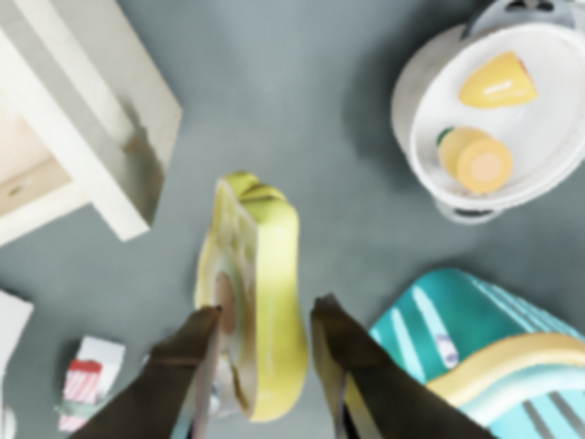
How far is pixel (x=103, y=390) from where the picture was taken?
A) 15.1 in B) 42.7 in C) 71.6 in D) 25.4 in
A)
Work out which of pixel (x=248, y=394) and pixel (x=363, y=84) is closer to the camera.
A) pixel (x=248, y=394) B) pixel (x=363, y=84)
A)
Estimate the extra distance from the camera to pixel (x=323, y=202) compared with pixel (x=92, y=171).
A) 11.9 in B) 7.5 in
B)
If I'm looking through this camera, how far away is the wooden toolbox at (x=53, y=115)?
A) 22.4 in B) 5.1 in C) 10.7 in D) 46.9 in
B)
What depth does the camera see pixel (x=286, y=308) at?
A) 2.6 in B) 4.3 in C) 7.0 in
B)
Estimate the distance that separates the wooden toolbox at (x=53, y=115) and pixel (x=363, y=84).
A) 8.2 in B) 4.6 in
A)
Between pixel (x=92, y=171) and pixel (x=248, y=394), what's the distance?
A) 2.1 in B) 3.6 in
B)
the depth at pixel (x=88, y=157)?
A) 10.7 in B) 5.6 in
B)
